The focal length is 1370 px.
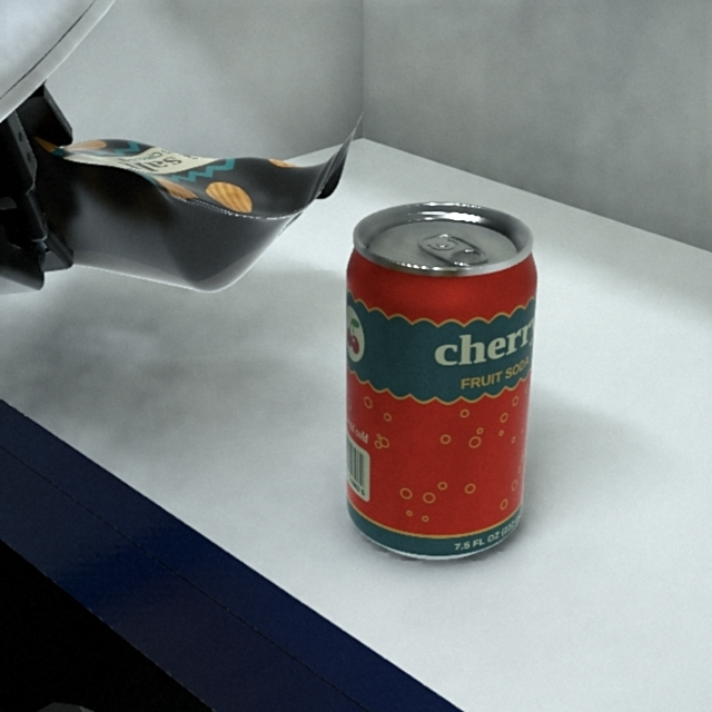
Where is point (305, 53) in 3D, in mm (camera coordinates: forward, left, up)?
(764, 28, 168)

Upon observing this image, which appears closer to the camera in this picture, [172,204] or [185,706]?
[172,204]

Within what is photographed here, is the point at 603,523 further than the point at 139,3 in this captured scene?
No

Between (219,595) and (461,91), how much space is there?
0.387 metres

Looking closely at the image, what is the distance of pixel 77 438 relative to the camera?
49.9 centimetres

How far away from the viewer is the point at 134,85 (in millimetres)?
691

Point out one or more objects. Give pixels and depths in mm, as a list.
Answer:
- black chip bag (115,206): 490 mm
- red can (423,287): 386 mm

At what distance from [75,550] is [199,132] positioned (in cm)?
28.7

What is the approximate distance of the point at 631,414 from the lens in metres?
0.516

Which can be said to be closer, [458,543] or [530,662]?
[530,662]

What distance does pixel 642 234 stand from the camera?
0.680 m

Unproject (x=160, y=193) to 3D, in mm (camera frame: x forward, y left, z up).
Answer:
(468, 67, 56)

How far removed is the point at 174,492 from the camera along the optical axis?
46.7 centimetres

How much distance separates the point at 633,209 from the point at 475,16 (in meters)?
0.135

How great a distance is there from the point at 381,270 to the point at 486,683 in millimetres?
119

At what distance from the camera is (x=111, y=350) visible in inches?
22.15

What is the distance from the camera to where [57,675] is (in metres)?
0.837

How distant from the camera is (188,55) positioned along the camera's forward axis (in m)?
0.709
